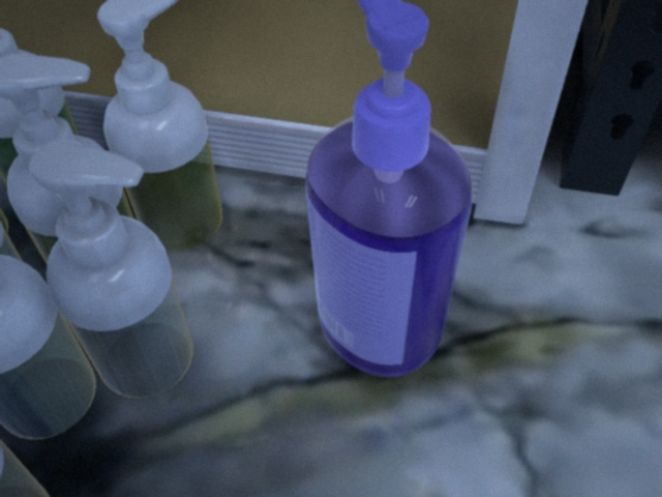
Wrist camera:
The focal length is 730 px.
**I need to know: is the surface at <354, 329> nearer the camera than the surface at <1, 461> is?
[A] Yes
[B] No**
[B] No

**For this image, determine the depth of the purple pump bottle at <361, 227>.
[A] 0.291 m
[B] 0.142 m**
[A] 0.291 m

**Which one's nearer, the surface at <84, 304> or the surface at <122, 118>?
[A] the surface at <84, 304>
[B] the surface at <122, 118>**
[A] the surface at <84, 304>

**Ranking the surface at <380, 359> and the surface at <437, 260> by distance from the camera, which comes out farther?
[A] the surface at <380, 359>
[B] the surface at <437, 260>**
[A] the surface at <380, 359>

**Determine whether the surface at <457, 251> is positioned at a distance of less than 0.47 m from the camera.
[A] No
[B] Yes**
[B] Yes

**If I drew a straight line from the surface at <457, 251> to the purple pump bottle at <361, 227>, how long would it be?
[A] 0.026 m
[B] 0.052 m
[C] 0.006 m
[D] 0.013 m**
[B] 0.052 m

